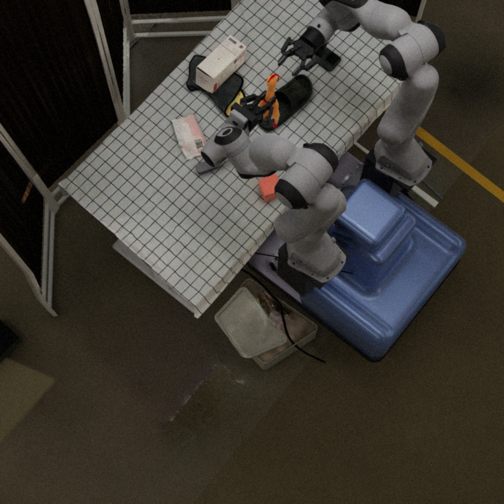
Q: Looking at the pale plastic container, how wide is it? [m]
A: 0.27 m.
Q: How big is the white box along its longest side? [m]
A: 0.23 m.
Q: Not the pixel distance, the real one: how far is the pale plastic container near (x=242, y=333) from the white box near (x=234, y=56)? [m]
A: 1.14 m.
